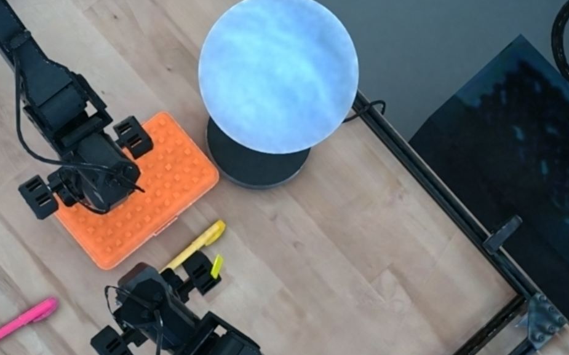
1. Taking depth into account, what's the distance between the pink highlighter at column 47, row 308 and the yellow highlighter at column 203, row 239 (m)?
0.24 m
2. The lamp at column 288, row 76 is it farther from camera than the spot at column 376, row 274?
no
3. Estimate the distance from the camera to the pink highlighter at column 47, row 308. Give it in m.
1.87 m
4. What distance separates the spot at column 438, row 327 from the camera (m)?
1.94 m
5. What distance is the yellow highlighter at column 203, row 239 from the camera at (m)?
1.92 m
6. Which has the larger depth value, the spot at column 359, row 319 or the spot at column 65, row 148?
the spot at column 359, row 319
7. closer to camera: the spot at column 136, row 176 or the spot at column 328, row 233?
the spot at column 136, row 176
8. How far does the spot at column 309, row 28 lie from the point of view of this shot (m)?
1.60 m
